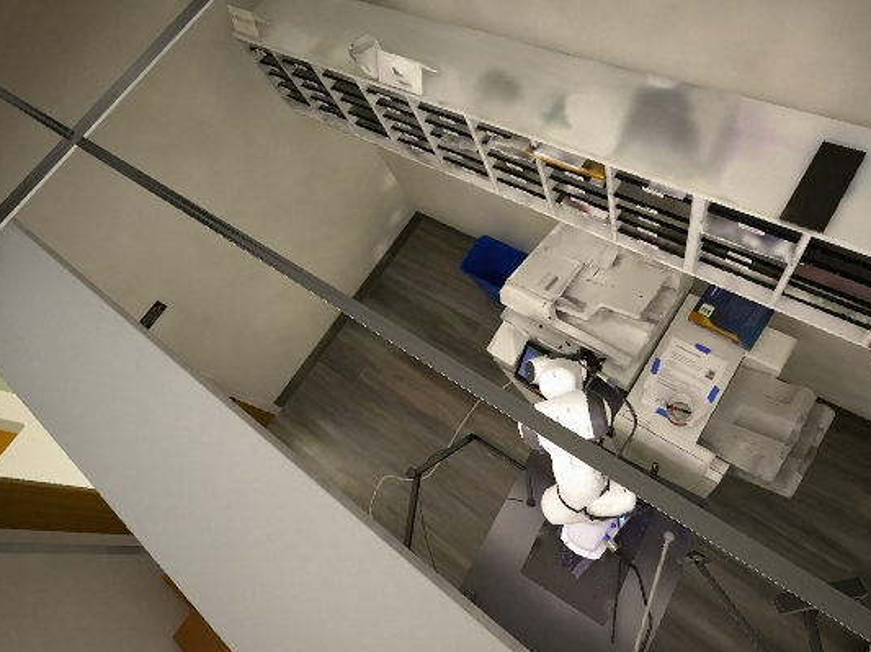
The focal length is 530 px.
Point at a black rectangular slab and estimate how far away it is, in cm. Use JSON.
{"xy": [835, 160], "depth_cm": 122.7}
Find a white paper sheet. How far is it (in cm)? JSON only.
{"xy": [662, 383], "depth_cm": 194.0}
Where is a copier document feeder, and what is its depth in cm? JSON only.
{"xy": [626, 303], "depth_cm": 186.9}
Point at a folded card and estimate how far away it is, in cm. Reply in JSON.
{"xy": [394, 71], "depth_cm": 170.8}
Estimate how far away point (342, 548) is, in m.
0.64
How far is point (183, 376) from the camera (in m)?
0.80
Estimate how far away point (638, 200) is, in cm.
150.0
